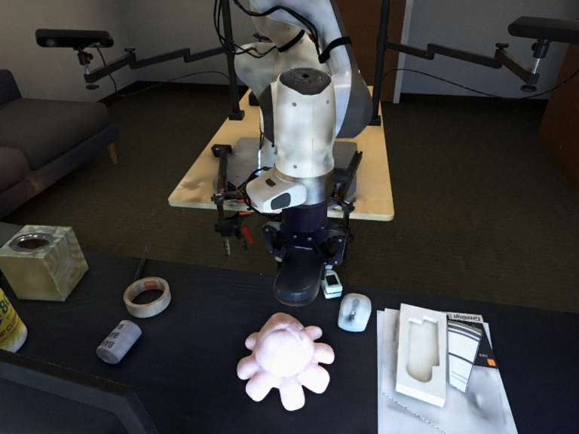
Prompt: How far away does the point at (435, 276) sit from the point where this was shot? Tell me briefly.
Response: Its depth is about 193.7 centimeters.

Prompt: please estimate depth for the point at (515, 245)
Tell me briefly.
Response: Depth: 212.6 centimeters.

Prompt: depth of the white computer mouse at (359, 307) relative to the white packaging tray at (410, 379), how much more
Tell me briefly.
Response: 13.1 centimeters more distance.

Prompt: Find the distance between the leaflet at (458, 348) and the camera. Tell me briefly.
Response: 73.5 centimeters from the camera.

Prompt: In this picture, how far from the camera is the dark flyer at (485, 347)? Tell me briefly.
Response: Estimated at 74.0 centimeters.

